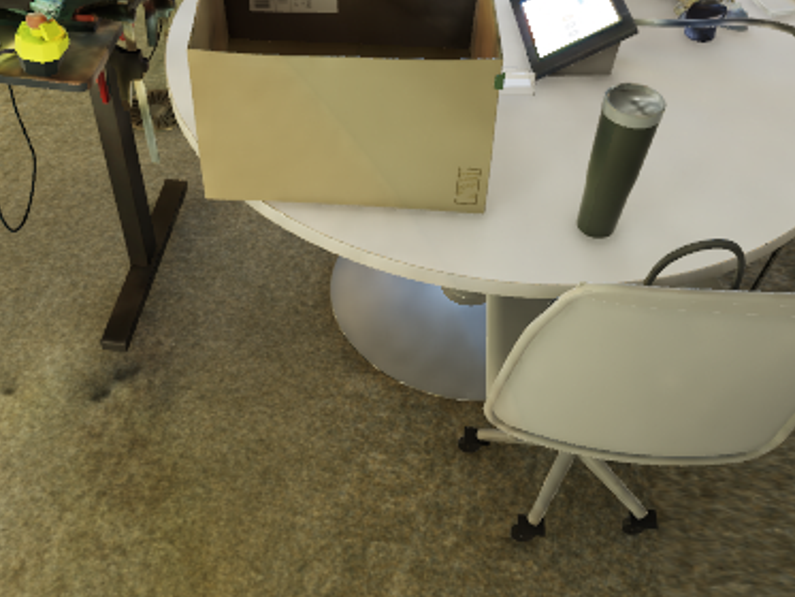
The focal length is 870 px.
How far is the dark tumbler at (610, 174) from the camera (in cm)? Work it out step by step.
Real span: about 24.0 cm
Endpoints: (590, 236), (641, 83)
Span in the image = sqrt((641 - 590)^2 + (236 - 83)^2) = 161 px
Distance = focal length * real span / span in the image = 870 * 24.0 / 161 = 129.7 cm
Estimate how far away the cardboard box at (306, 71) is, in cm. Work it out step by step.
Real span: about 44.8 cm
Endpoints: (187, 65), (504, 81)
Span in the image = sqrt((504 - 187)^2 + (81 - 65)^2) = 317 px
Distance = focal length * real span / span in the image = 870 * 44.8 / 317 = 123.0 cm
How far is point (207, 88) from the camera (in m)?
1.254
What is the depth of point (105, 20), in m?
1.666
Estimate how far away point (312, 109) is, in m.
1.274
